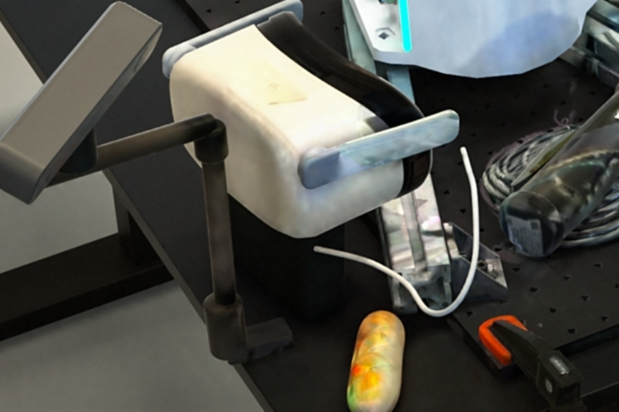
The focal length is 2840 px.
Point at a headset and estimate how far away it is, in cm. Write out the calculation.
Location: (369, 137)
Endpoints: (235, 198), (340, 54)
Size in the image = sqrt((340 - 235)^2 + (198 - 54)^2) = 178 px
Real size: about 12.3 cm
Distance from the camera = focal length * real size / size in the image = 2840 * 12.3 / 178 = 196.2 cm
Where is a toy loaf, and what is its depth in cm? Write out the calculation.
Location: (369, 359)
Endpoints: (352, 359), (402, 365)
Size in the image = sqrt((402 - 352)^2 + (365 - 359)^2) = 50 px
Real size: about 3.3 cm
Distance from the camera = focal length * real size / size in the image = 2840 * 3.3 / 50 = 187.4 cm
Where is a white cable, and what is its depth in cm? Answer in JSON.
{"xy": [445, 312], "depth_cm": 182.3}
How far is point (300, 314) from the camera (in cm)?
196.2
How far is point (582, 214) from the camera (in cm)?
197.4
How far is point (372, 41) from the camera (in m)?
2.110
